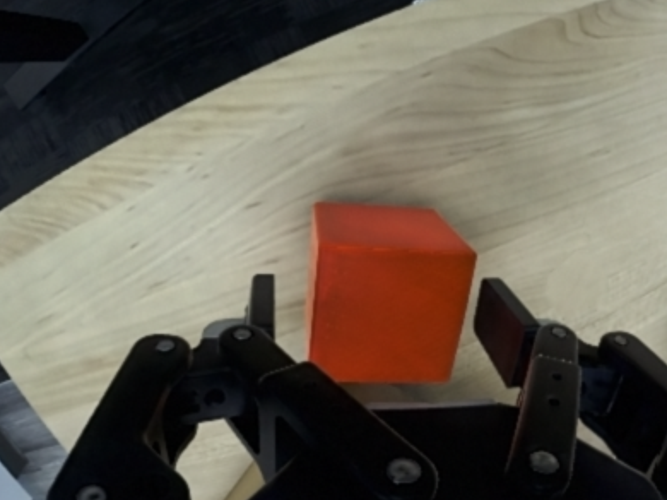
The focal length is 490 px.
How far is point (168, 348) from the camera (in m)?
0.109
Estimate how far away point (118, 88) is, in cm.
102.0
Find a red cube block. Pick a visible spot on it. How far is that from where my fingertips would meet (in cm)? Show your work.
Where the fingertips would meet: pixel (375, 292), depth ~ 17.0 cm
Red cube block: pixel (414, 321), depth ~ 15.4 cm
Ahead = object depth - fingertip depth = 15.4 - 17.0 = -1.6 cm
Right of the fingertips ~ 1.0 cm
Down from the fingertips ~ 0.8 cm
Straight-line distance = sqrt(ahead**2 + right**2 + down**2) = sqrt((-1.6)**2 + 1.0**2 + 0.8**2) = 2.0 cm
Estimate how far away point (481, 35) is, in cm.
17.2
